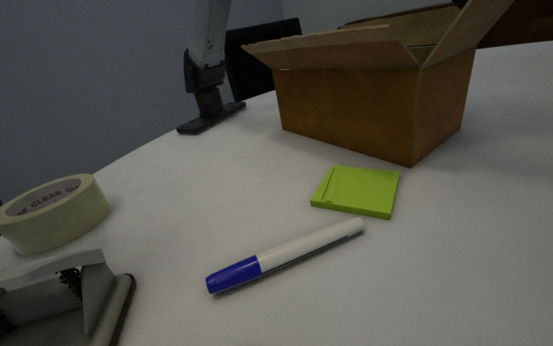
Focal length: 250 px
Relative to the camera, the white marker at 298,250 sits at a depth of 195 mm.
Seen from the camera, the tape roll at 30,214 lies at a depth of 261 mm.
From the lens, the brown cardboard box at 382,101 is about 282 mm away.
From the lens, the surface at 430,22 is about 352 mm away.
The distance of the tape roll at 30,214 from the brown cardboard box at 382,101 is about 402 mm.
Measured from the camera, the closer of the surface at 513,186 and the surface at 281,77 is the surface at 513,186.
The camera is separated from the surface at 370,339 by 145 mm.
